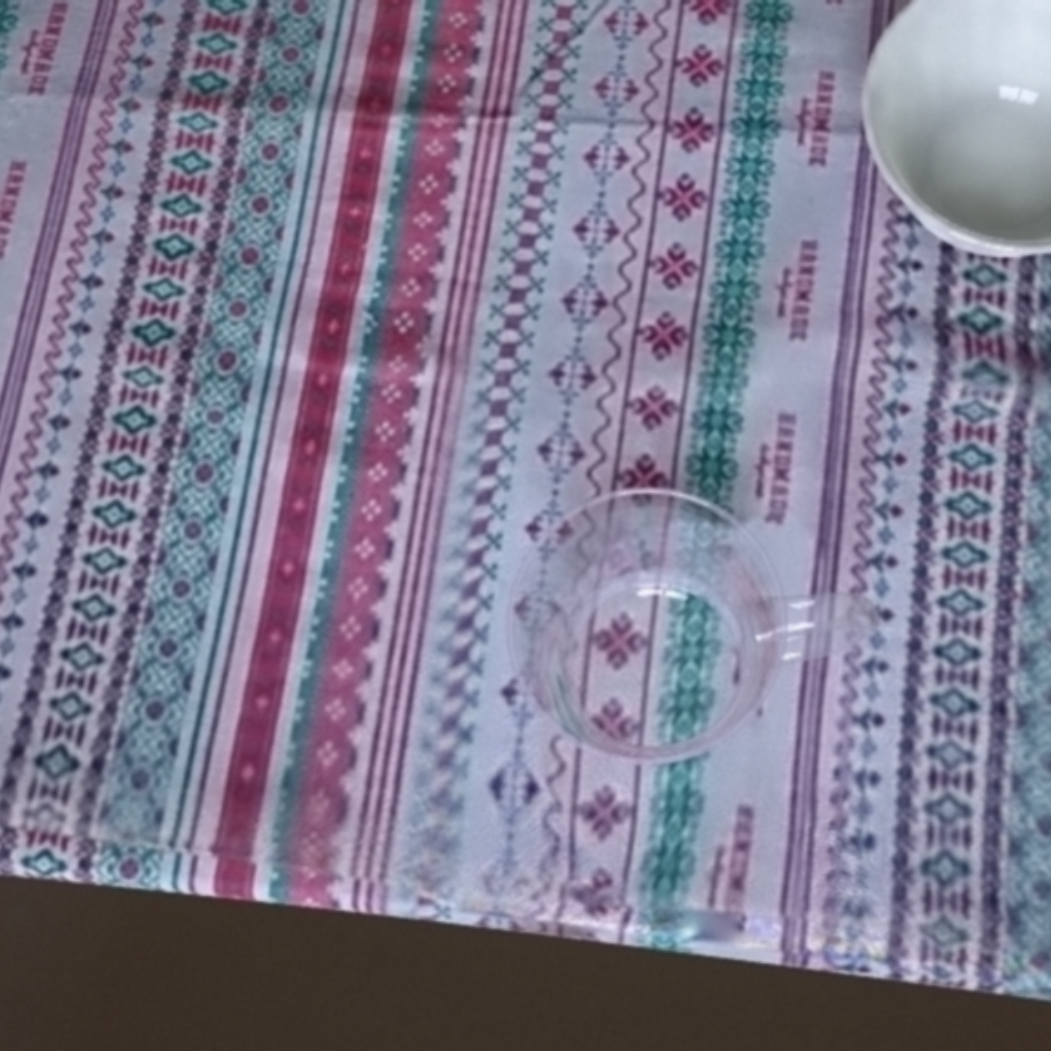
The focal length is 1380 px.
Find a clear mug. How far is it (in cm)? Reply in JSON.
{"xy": [688, 617], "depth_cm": 46.9}
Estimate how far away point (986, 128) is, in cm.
51.4
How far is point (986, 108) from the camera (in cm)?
51.4
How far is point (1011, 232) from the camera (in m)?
0.502
